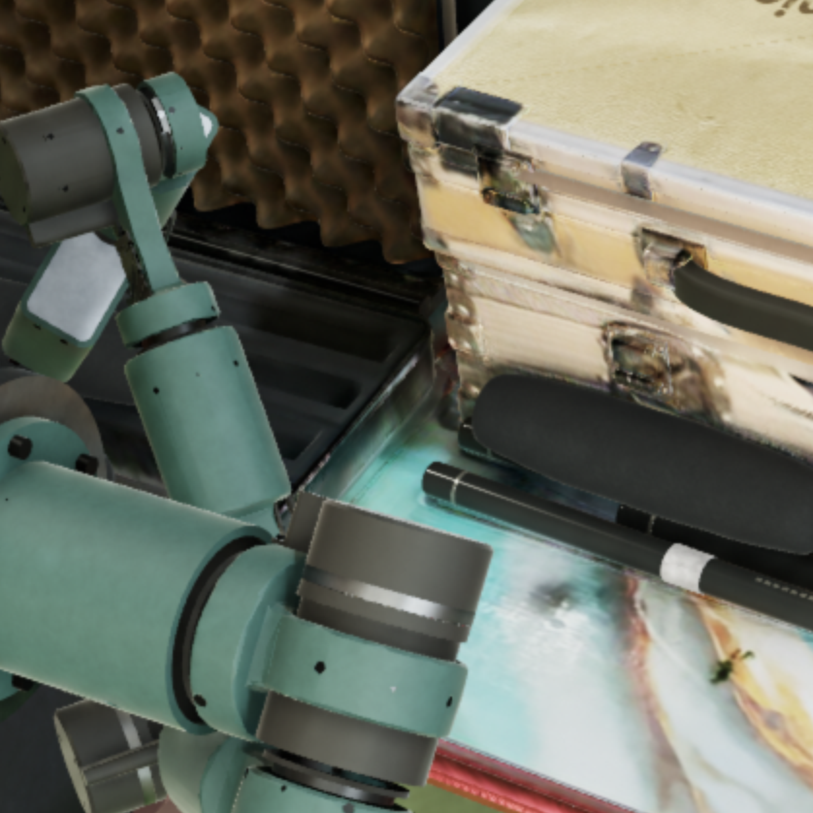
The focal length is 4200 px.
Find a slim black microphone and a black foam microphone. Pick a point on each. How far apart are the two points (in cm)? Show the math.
Slim black microphone: pixel (693, 563), depth ≈ 231.5 cm
Black foam microphone: pixel (682, 484), depth ≈ 230.4 cm
Offset across the image ≈ 4.4 cm
Depth offset = 231.5 − 230.4 = 1.1 cm
Distance = √(offset across the image² + depth offset²) = √(4.4² + 1.1²) = 4.5 cm
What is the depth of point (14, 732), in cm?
322.0
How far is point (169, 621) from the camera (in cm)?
176.1
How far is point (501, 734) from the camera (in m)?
2.279
